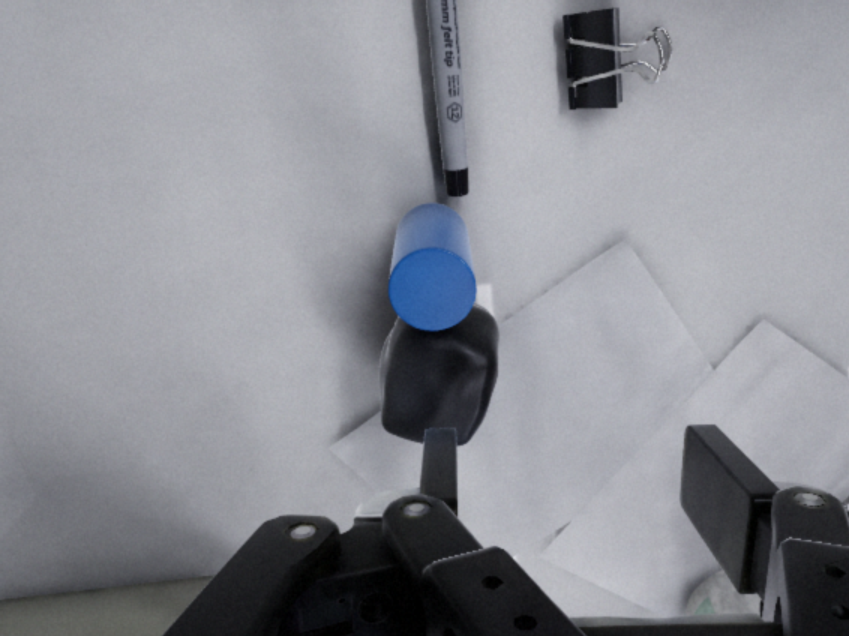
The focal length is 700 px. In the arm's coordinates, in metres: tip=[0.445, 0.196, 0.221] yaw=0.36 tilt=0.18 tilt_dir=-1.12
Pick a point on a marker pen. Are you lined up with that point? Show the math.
Marker pen: at (446, 47)
Going straight down, the gripper lands at: (509, 265)
Error right in the picture ≈ -0.026 m
Error up in the picture ≈ 0.085 m
Picture right, in the arm's axes = (cos(yaw), sin(yaw)) = (cos(0.36), sin(0.36)) = (0.936, 0.352)
Picture up, in the arm's axes = (-sin(yaw), cos(yaw)) = (-0.352, 0.936)
Move = error right × picture right + error up × picture up = -0.026 × (0.936, 0.352) + 0.085 × (-0.352, 0.936) = (-0.054, 0.070) m
Target = tip + move = (0.445, 0.196) + (-0.054, 0.070) = (0.391, 0.266) m
Distance to move = √((-0.054)² + 0.070²) = 0.088 m
Lined up (within 0.02 m)? 0.088 ≥ 0.02, so no
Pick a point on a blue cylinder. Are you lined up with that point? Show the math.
Blue cylinder: at (417, 281)
Going straight down, the gripper lands at: (509, 265)
Error right in the picture ≈ -0.037 m
Error up in the picture ≈ 0.016 m, ignoring height (the point only appears below the landing spot because of the viewpoint)
Picture right, in the arm's axes = (cos(yaw), sin(yaw)) = (cos(0.36), sin(0.36)) = (0.936, 0.352)
Picture up, in the arm's axes = (-sin(yaw), cos(yaw)) = (-0.352, 0.936)
Move = error right × picture right + error up × picture up = -0.037 × (0.936, 0.352) + 0.016 × (-0.352, 0.936) = (-0.040, 0.002) m
Target = tip + move = (0.445, 0.196) + (-0.040, 0.002) = (0.405, 0.198) m
Distance to move = √((-0.040)² + 0.002²) = 0.040 m
Lined up (within 0.02 m)? 0.040 ≥ 0.02, so no
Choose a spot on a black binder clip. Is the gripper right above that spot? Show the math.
Black binder clip: at (599, 27)
Going straight down, the gripper lands at: (509, 265)
Error right in the picture ≈ 0.028 m
Error up in the picture ≈ 0.091 m
Picture right, in the arm's axes = (cos(yaw), sin(yaw)) = (cos(0.36), sin(0.36)) = (0.936, 0.352)
Picture up, in the arm's axes = (-sin(yaw), cos(yaw)) = (-0.352, 0.936)
Move = error right × picture right + error up × picture up = 0.028 × (0.936, 0.352) + 0.091 × (-0.352, 0.936) = (-0.006, 0.095) m
Target = tip + move = (0.445, 0.196) + (-0.006, 0.095) = (0.439, 0.291) m
Distance to move = √((-0.006)² + 0.095²) = 0.095 m
Lined up (within 0.02 m)? 0.095 ≥ 0.02, so no
